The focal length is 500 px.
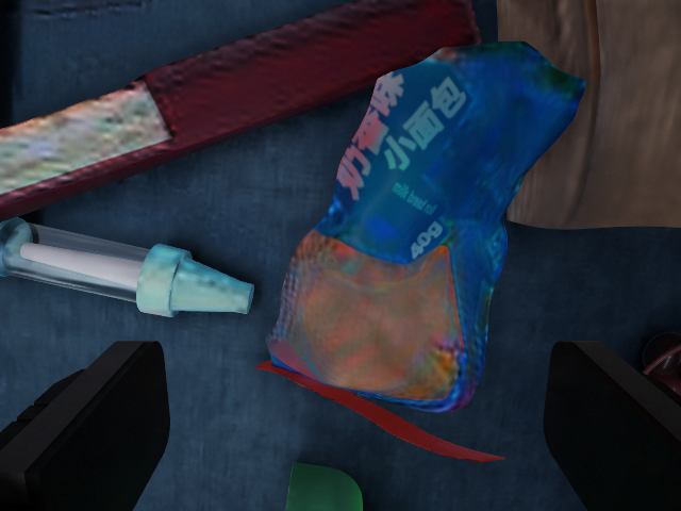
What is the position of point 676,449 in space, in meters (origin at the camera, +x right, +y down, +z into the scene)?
(0.039, 0.022, 0.057)

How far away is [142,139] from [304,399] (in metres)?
0.138

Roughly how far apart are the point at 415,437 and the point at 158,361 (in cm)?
11.3

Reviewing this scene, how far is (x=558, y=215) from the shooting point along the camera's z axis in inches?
6.86

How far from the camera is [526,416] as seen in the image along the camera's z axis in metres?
0.243

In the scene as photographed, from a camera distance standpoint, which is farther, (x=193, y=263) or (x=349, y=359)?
(x=193, y=263)

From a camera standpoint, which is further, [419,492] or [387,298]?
[419,492]

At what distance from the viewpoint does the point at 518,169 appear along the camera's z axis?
0.584ft

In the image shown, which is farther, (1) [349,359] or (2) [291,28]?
(2) [291,28]

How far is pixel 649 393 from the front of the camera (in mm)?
69

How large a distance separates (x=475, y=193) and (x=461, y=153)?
0.017m

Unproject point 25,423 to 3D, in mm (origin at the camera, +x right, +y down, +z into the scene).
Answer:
(-44, 23, 69)

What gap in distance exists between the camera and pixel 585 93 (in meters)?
0.165

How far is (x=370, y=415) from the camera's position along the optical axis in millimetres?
189

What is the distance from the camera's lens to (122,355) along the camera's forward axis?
0.081 metres

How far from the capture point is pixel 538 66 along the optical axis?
0.529ft

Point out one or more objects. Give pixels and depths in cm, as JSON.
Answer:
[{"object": "blue pouch", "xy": [414, 327], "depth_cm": 16.9}]

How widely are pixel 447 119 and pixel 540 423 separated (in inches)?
6.55
